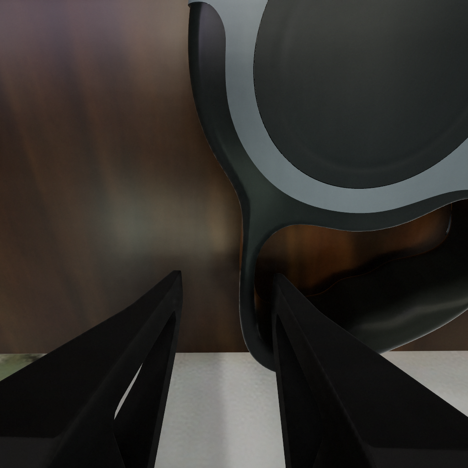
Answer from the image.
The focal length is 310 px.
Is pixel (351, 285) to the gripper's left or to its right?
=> right
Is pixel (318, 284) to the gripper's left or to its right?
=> right
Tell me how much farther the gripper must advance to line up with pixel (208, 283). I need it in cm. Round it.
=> 2 cm.
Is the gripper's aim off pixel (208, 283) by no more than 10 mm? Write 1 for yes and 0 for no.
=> 0
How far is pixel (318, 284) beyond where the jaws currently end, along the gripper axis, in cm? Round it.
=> 2 cm more.
